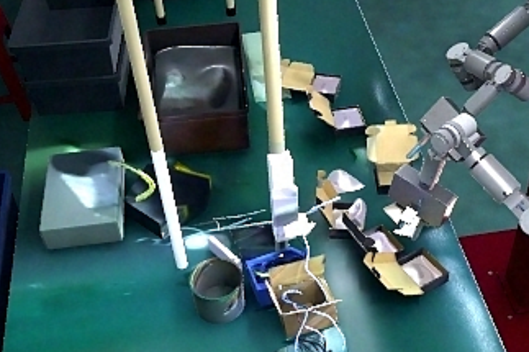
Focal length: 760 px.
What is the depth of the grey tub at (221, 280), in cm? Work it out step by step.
True size ≈ 15.7 cm
Opposite edges: (213, 258), (219, 323)
Size in pixels = √((219 − 213)² + (323 − 258)²) = 65 px
Depth = focal length × true size / size in pixels = 760 × 15.7 / 65 = 183.6 cm
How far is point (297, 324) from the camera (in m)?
1.774
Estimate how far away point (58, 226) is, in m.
1.987
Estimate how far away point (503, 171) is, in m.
1.587
